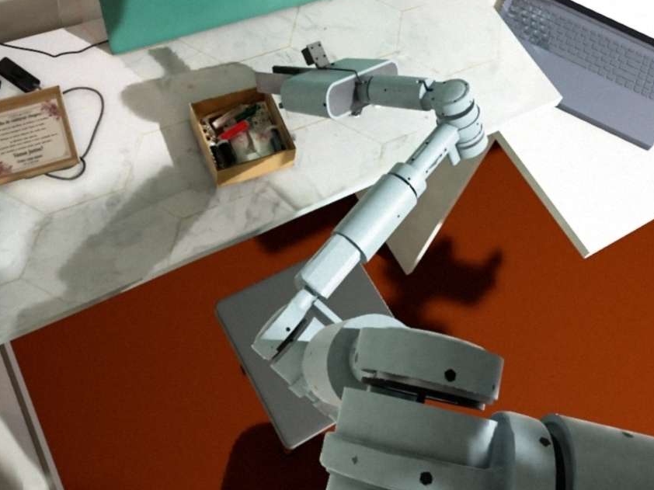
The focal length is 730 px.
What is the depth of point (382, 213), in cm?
82.9
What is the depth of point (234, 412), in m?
1.742
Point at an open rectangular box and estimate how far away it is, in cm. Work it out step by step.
Position in the image: (248, 95)
Edge pixels: (230, 92), (255, 176)
Size in the image = √((255 − 230)² + (176 − 92)²) = 88 px
Actual size ≈ 13.4 cm
Distance from the camera = focal length × actual size / size in the image = 730 × 13.4 / 88 = 111.2 cm
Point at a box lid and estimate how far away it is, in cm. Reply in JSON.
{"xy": [36, 125], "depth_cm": 107.5}
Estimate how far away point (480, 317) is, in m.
1.961
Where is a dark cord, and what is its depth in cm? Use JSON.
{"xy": [71, 89], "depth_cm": 110.9}
